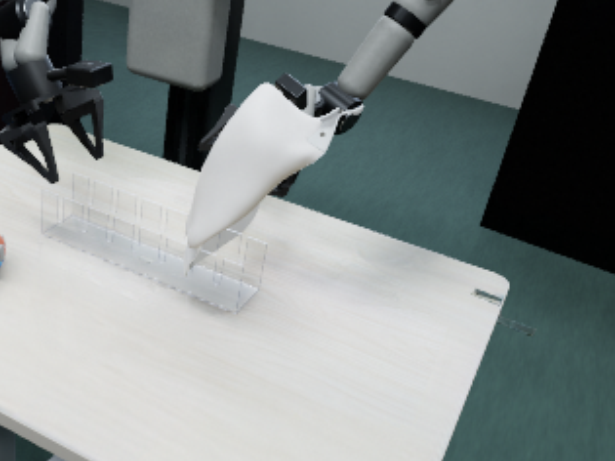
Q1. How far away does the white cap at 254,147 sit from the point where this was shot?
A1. 77.2 centimeters.

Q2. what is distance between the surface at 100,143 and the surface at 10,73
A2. 14.6 centimeters.

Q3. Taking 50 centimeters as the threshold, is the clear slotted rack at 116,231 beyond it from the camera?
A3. Yes.

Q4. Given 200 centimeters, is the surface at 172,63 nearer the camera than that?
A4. Yes.

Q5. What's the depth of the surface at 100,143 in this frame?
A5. 98.7 centimeters.

